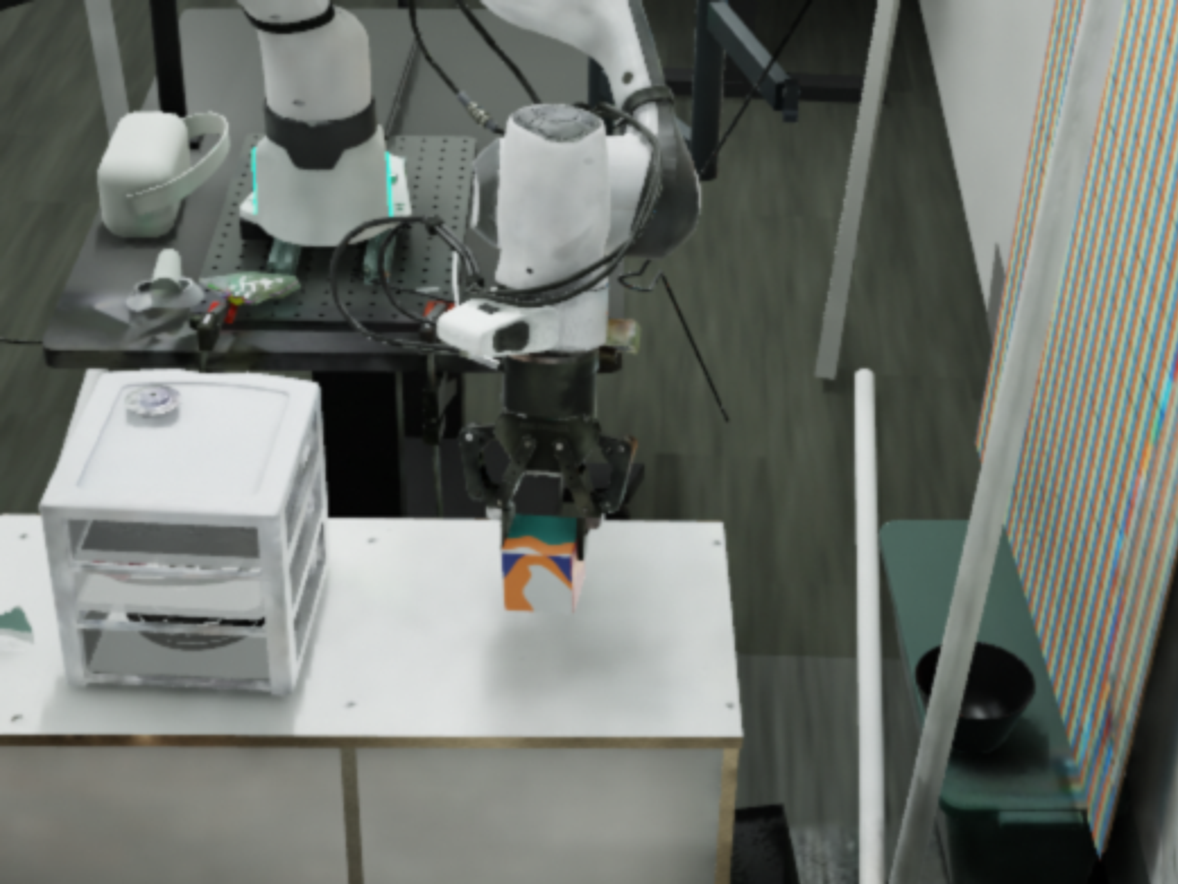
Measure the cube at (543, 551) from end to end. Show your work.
Physical span ≈ 7.8 cm
Edges: (540, 612), (546, 515)
Apparent span = √((546 - 540)² + (612 - 515)²) = 97 px
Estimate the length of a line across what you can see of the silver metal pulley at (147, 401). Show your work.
Physical span ≈ 4.3 cm
Edges: (124, 401), (180, 401)
Apparent span = 180 - 124 = 56 px
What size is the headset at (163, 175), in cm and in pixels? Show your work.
Physical span ≈ 12.3 cm
Edges: (97, 175), (211, 175)
Apparent span = 211 - 97 = 114 px
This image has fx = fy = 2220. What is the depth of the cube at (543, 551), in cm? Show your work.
Depth = focal length × physical span / apparent span = 2220 × 7.8 / 97 = 178.5 cm
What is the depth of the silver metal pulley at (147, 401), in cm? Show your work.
Depth = focal length × physical span / apparent span = 2220 × 4.3 / 56 = 170.5 cm
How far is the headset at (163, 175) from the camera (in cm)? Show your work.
Depth = focal length × physical span / apparent span = 2220 × 12.3 / 114 = 239.5 cm
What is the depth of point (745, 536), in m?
3.421
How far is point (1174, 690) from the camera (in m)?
2.521
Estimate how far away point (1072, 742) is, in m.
2.734
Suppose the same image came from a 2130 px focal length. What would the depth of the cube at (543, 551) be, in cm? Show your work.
Depth = focal length × physical span / apparent span = 2130 × 7.8 / 97 = 171.3 cm
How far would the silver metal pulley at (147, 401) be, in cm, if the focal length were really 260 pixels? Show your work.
Depth = focal length × physical span / apparent span = 260 × 4.3 / 56 = 20.0 cm
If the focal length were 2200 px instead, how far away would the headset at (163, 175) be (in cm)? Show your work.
Depth = focal length × physical span / apparent span = 2200 × 12.3 / 114 = 237.4 cm
